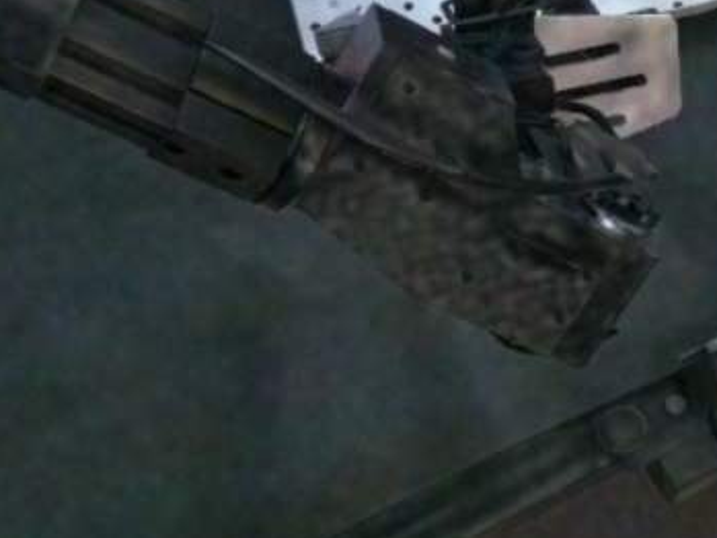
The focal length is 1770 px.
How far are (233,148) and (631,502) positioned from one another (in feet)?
3.68

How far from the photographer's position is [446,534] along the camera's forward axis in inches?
30.60

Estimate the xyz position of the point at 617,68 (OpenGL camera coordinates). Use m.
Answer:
(0.096, 0.075, -0.656)

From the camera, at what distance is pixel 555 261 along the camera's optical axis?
0.54 m

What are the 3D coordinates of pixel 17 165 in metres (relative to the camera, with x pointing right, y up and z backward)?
(-0.163, 0.050, -0.854)

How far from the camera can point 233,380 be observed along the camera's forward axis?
807mm

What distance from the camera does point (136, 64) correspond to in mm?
500

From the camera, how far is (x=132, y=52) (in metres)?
0.50

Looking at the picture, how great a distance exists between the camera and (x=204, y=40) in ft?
1.67

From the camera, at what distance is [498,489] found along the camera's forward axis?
78.5cm

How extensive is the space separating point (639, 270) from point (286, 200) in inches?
4.40

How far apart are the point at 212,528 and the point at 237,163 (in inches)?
12.15

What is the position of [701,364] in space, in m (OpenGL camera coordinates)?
(0.148, -0.041, -0.763)

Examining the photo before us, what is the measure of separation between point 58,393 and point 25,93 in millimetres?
327

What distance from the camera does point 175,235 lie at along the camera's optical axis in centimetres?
83.7

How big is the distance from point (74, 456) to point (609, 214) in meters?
0.34

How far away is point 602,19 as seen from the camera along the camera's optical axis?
2.115 ft
